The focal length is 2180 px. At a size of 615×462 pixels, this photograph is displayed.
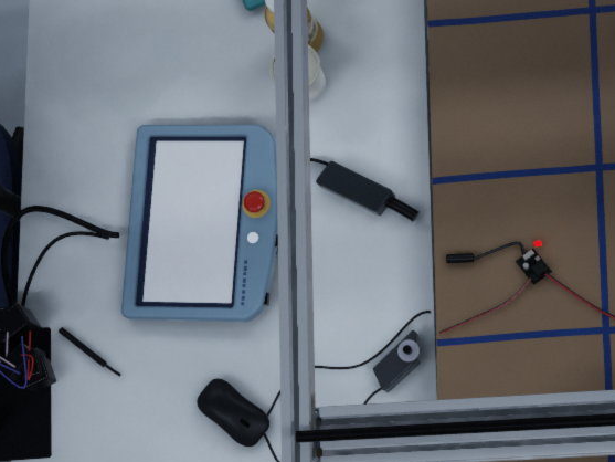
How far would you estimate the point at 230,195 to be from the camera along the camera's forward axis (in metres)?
3.261

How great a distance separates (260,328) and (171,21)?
510 mm

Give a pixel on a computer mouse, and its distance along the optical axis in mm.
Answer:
(224, 408), 3182 mm

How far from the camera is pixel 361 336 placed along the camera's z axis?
319.5 cm

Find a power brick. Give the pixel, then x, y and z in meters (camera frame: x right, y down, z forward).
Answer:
[368, 198], at (0.089, -0.048, 3.205)

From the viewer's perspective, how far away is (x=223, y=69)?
3338 mm

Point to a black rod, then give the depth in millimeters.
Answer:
(101, 361), 3268 millimeters

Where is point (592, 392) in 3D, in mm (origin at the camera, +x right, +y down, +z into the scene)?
(278, 158, 2122)

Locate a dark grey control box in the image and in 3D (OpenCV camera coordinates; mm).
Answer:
[398, 361], at (131, 189, 3143)

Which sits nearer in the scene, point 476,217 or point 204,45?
point 476,217

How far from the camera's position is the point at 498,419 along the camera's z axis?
213.7 centimetres

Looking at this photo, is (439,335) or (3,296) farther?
(3,296)

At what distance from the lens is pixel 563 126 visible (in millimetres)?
3112

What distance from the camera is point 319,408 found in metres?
2.181

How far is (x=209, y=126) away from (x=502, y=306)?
1.786ft

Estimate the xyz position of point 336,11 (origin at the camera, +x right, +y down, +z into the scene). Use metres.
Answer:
(0.044, -0.334, 3.316)

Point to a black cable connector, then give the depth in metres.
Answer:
(467, 256), 3.088 metres

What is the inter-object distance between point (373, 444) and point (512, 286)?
0.953 m

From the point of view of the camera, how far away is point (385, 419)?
7.126 feet

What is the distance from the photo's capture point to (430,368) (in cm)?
316.1

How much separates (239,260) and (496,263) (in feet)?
1.296
